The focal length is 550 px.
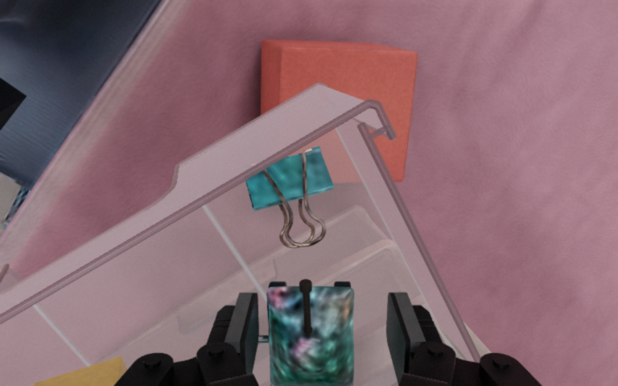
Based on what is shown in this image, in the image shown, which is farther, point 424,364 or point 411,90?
point 411,90

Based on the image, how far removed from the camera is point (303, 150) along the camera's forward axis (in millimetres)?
212

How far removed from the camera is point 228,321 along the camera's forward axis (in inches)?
7.72

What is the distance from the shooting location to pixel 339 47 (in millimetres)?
278

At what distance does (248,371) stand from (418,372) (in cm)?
5.9

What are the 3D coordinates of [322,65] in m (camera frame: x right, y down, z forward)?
(0.007, -0.062, 0.268)

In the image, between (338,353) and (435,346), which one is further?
(338,353)

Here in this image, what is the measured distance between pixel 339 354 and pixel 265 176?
0.245 feet

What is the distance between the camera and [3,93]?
1.907 ft

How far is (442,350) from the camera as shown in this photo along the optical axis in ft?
0.55

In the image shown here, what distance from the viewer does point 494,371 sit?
0.523 feet

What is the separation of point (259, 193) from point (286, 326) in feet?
0.17

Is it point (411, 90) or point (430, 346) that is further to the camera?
point (411, 90)

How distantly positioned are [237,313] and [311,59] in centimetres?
13.2

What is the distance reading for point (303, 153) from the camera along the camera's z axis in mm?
210

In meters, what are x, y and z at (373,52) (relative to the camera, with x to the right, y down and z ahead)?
(0.032, -0.070, 0.272)

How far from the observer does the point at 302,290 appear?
0.636ft

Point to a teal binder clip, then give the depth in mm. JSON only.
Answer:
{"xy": [283, 175], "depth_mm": 208}
